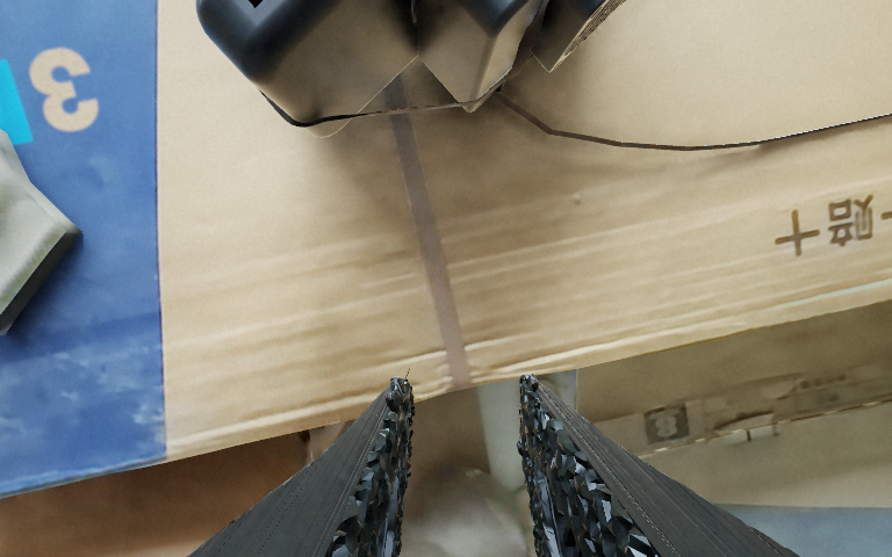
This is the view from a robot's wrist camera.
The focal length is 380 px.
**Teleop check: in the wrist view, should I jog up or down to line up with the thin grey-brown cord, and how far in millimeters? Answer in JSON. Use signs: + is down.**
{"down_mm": -69}

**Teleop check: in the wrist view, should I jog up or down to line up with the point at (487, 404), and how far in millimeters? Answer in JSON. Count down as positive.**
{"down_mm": 135}

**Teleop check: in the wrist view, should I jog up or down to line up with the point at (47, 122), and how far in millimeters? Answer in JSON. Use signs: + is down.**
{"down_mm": -60}

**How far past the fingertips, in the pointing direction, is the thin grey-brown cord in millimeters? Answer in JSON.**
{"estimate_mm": 107}

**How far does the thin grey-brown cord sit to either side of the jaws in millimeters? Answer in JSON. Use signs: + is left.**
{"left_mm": -18}

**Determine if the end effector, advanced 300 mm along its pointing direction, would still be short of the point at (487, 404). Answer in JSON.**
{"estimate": false}

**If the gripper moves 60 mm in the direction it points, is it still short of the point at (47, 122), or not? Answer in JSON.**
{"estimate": true}

